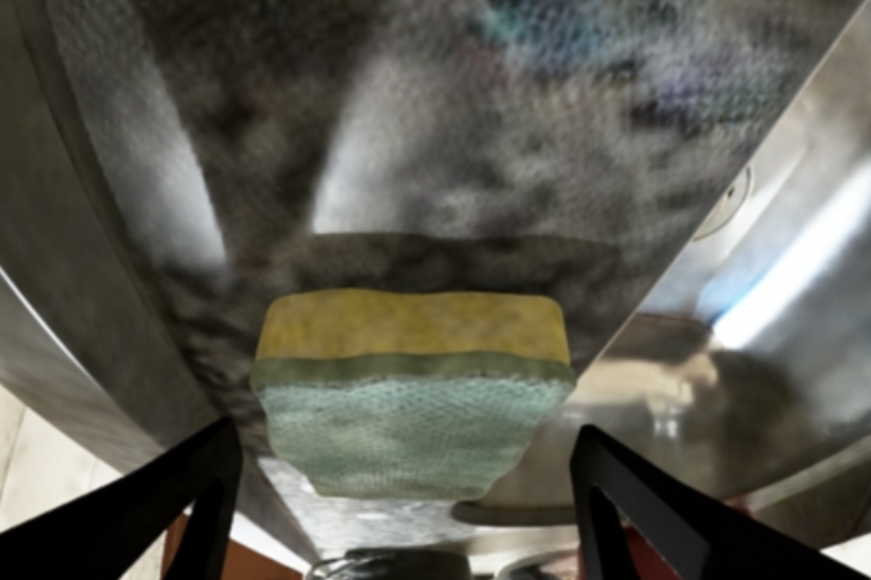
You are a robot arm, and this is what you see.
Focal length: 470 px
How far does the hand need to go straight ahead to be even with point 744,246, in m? 0.206 m.
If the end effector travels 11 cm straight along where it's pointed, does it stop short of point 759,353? Yes.
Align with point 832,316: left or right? Right.
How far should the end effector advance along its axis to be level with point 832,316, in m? 0.149 m.
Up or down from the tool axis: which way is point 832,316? Down.
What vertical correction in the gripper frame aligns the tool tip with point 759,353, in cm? 11.1 cm down.
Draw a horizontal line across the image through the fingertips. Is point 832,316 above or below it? Above.
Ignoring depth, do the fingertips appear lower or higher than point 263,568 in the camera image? Higher.
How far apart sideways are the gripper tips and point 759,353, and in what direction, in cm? 31.3 cm to the right.
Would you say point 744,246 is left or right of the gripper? Right.
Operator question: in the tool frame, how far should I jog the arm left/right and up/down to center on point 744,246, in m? 0.255 m to the right / 0.015 m down.
